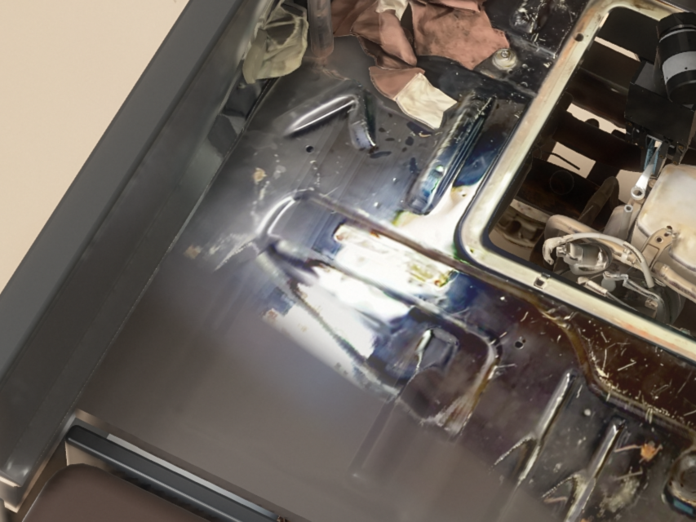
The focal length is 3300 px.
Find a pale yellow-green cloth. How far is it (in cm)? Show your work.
Pixel: (280, 37)
Opposite edges: (265, 78), (299, 5)
Apparent span = √((299 − 265)² + (78 − 5)²) = 81 px
Actual span ≈ 11.3 cm
Depth = focal length × actual span ÷ apparent span = 3300 × 11.3 ÷ 81 = 460.4 cm
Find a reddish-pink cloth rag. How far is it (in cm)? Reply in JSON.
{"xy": [460, 28], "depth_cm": 451.9}
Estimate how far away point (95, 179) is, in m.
4.03
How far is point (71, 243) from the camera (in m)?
3.99
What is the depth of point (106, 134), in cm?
406.4
